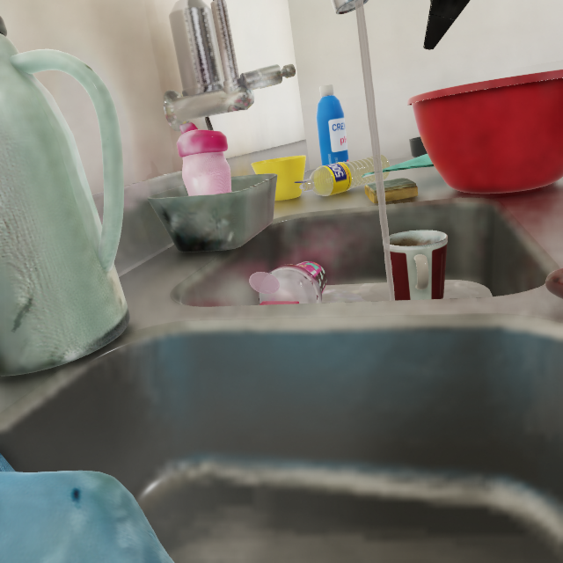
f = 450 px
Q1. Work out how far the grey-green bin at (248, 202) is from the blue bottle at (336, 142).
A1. Around 49.1 cm.

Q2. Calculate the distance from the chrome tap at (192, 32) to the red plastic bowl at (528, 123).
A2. I'd say 46.0 cm.

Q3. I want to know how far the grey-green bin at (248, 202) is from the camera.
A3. The grey-green bin at (248, 202) sits about 56.5 cm away.

